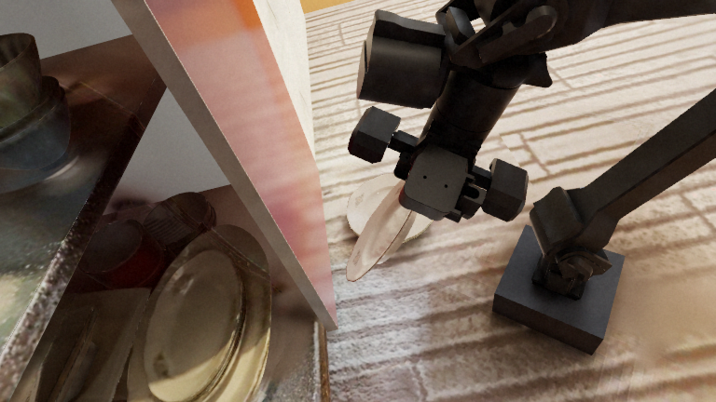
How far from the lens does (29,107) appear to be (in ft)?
0.985

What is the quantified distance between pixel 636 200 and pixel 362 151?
0.968ft

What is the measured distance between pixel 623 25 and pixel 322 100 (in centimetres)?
88.4

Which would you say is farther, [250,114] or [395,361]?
[395,361]

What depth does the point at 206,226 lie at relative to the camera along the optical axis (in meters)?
0.676

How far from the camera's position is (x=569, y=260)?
43.3 centimetres

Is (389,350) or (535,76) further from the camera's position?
(389,350)

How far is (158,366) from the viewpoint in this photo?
47.6 cm

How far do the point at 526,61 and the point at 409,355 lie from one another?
45.0cm

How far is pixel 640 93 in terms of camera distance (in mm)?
853

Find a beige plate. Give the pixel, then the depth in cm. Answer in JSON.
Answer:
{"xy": [195, 351], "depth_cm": 49.1}

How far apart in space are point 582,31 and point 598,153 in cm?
61.5

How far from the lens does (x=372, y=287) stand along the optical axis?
66.0 cm

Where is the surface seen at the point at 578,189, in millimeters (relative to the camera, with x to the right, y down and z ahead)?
(259, -14, 435)

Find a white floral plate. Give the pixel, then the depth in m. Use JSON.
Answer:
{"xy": [375, 246], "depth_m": 0.536}

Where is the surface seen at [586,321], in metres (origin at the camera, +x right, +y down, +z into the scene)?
(0.304, 0.160, 0.493)

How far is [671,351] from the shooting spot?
50.4 centimetres

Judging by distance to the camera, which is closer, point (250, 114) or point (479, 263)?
point (250, 114)

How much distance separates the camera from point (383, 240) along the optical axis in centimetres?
51.5
